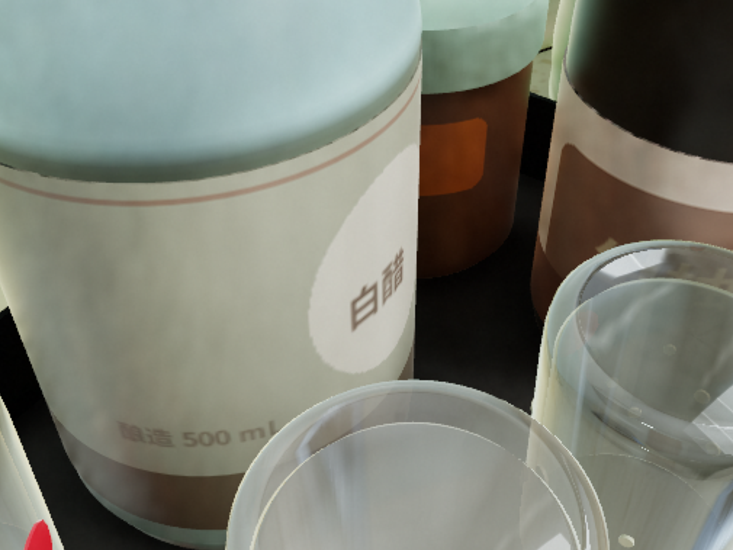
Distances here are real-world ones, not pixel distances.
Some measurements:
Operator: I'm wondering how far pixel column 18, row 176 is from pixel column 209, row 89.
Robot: My estimate is 0.033 m.
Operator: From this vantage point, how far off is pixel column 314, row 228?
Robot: Maybe 0.135 m.
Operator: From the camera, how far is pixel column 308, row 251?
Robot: That's 0.137 m.
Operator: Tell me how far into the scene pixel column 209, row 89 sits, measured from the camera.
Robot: Approximately 0.114 m.
